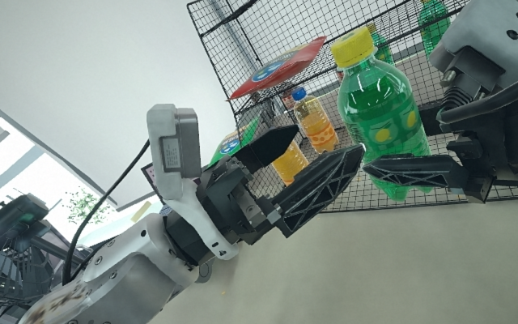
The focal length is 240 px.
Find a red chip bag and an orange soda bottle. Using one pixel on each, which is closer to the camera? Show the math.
Red chip bag: pixel (254, 83), depth ≈ 40.3 cm
Orange soda bottle: pixel (320, 135), depth ≈ 53.2 cm
Comparison: 40.3 < 53.2
Answer: red chip bag
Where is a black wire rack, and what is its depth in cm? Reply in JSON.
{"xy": [411, 31], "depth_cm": 28.5}
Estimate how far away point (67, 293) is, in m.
0.154
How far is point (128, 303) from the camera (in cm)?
14.8
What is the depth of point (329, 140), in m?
0.539
